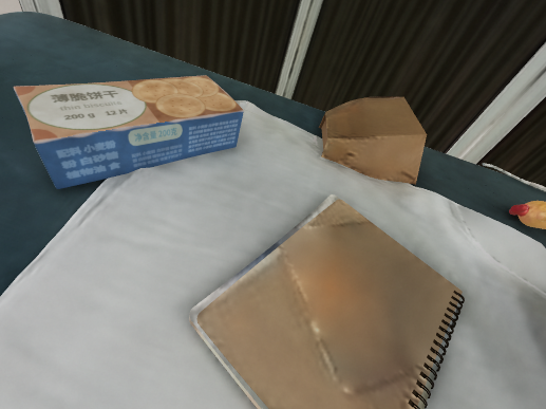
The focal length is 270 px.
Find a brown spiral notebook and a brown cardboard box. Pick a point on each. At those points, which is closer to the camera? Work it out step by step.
Brown spiral notebook: at (366, 350), depth ≈ 20.5 cm
Brown cardboard box: at (389, 124), depth ≈ 37.6 cm
Compare the depths: 20.5 < 37.6
Answer: brown spiral notebook
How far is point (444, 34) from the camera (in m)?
0.563
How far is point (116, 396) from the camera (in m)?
0.162
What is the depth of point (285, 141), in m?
0.386
